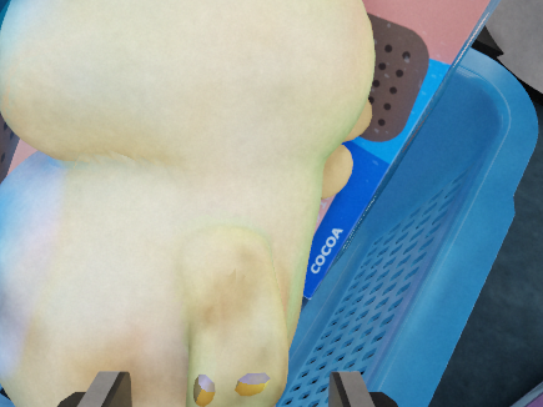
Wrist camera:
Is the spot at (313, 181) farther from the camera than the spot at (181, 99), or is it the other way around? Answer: the spot at (313, 181)
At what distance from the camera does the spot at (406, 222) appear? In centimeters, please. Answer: ~28.1 cm
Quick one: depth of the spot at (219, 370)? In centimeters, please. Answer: ~14.3 cm
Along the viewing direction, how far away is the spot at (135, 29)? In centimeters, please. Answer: ~14.8 cm
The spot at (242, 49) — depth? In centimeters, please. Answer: ~15.1 cm
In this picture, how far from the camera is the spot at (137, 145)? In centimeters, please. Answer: ~16.2 cm
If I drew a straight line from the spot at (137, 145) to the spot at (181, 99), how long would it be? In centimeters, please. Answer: ~2.0 cm
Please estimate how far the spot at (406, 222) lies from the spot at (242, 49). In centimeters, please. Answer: ~15.5 cm
